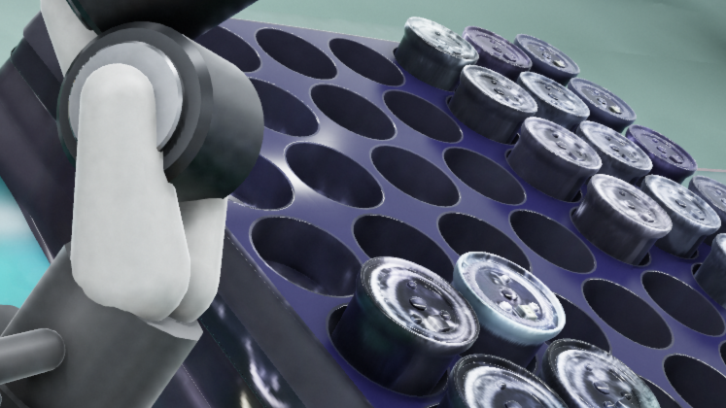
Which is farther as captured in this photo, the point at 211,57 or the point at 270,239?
the point at 270,239

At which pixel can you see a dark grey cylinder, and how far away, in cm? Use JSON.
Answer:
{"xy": [491, 100], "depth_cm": 94.5}

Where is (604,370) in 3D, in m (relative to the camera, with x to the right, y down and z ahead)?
(0.136, 0.094, 0.651)

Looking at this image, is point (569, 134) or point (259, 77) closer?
point (259, 77)

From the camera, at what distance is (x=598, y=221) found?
0.878 meters

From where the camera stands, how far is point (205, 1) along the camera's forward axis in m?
0.388

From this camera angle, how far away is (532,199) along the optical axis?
2.947 feet

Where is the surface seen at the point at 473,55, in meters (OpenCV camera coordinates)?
(0.099, -0.132, 1.028)

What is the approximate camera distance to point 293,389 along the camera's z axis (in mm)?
597

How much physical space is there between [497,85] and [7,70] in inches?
16.18

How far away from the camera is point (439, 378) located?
61.7 cm

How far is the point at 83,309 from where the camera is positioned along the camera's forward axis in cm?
36.7

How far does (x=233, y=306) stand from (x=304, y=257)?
9.1 cm

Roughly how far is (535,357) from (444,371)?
10.1 cm

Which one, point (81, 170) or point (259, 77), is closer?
point (81, 170)

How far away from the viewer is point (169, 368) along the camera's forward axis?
385mm

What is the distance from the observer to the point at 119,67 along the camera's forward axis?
0.362 m
